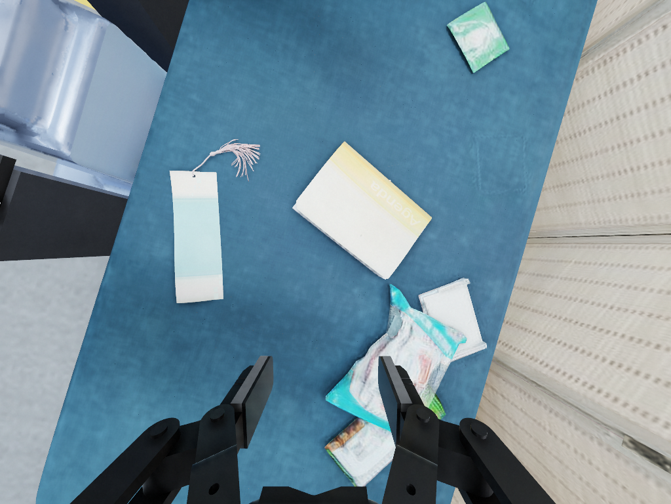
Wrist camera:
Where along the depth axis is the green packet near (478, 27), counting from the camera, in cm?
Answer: It's roughly 36.5 cm from the lens.
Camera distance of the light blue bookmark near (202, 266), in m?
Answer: It's roughly 0.325 m from the lens.
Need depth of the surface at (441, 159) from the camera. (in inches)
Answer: Roughly 14.8 in.
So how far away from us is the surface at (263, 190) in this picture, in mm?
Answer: I'd say 338 mm.
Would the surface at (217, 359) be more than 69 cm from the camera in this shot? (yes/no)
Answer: No
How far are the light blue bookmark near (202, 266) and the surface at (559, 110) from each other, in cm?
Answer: They're about 74.1 cm apart.
